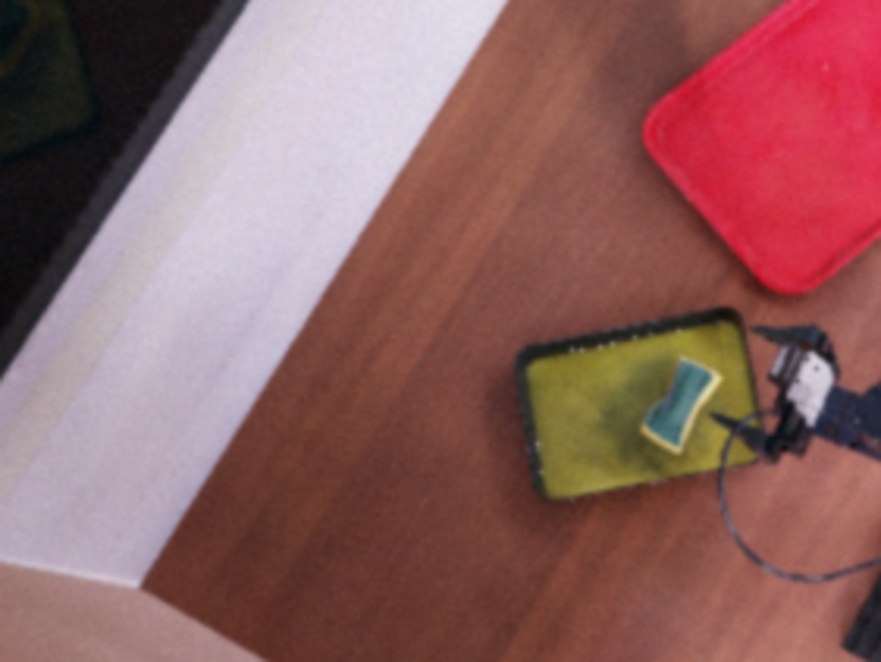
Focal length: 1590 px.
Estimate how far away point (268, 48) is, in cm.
161.0
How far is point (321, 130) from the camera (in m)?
1.726
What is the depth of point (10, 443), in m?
1.545
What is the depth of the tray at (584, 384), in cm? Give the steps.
Physical size ≈ 27.0 cm
Edge pixels: (523, 428), (755, 381)
Size in the image = √((755 − 523)² + (428 − 381)²) = 237 px
Distance = focal length × physical size / size in the image = 1590 × 27.0 / 237 = 181.1 cm
